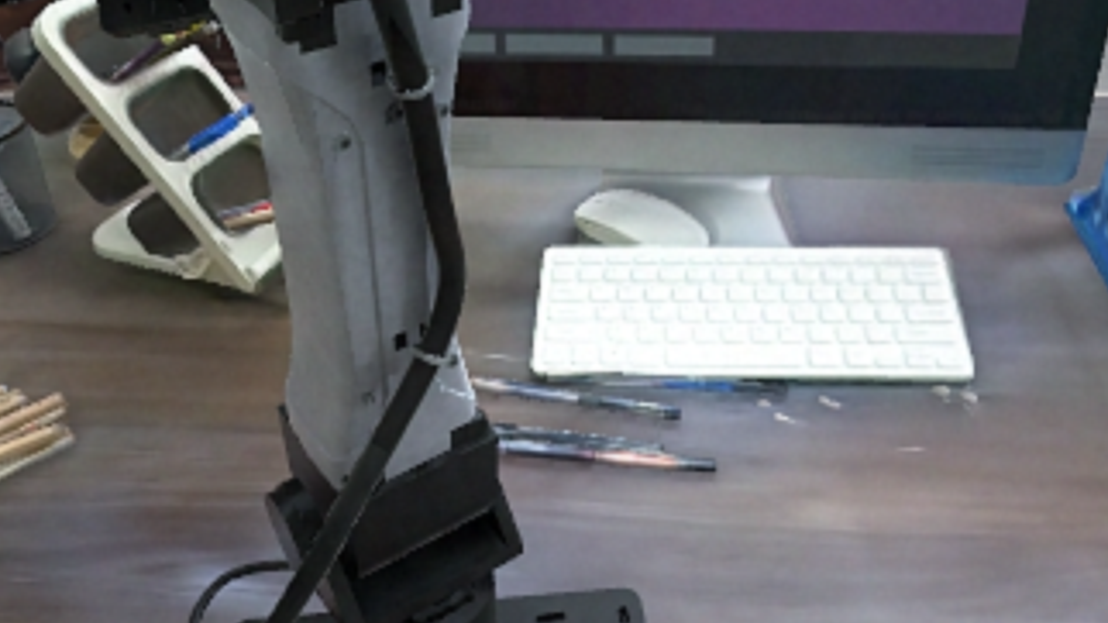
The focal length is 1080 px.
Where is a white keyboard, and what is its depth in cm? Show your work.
Position in the image: (586, 321)
Opposite edges: (536, 314), (962, 314)
Size in pixels = 962 - 536 = 426 px
Actual size ~ 28.9 cm
Depth = focal length * actual size / size in pixels = 1080 * 28.9 / 426 = 73.3 cm
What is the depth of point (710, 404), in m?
0.687
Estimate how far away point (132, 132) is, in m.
0.746
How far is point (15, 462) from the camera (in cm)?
64.9
